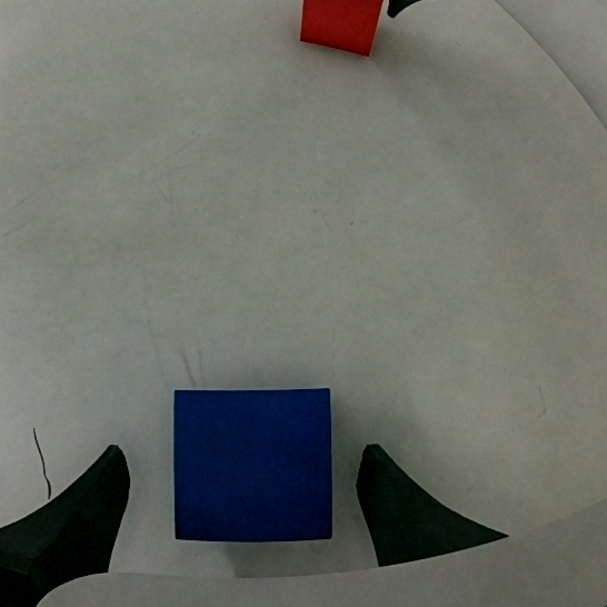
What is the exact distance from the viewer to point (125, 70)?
0.214 meters

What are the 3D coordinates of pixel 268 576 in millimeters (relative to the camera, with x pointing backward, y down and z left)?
(-146, 123, 12)

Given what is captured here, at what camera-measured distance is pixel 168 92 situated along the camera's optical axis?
0.690 feet

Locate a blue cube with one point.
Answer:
[238, 455]

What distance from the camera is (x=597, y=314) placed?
0.652 feet

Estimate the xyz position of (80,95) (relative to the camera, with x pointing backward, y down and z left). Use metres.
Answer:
(-0.206, -0.142, 0.146)

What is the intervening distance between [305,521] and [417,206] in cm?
16.4

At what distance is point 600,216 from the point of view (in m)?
0.221

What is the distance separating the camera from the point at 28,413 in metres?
0.152

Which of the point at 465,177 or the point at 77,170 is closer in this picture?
the point at 77,170

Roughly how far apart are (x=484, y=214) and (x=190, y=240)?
163 mm

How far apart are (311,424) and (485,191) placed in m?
0.175

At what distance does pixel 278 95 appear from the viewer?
0.709 ft

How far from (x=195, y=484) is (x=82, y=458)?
0.265 ft

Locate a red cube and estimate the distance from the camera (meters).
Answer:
(340, 11), 0.202 meters

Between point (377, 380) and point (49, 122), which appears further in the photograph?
point (49, 122)

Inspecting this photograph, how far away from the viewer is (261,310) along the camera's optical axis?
17.9cm

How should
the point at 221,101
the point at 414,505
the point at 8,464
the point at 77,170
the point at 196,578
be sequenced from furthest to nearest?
1. the point at 221,101
2. the point at 77,170
3. the point at 8,464
4. the point at 414,505
5. the point at 196,578

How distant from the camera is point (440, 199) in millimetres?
206
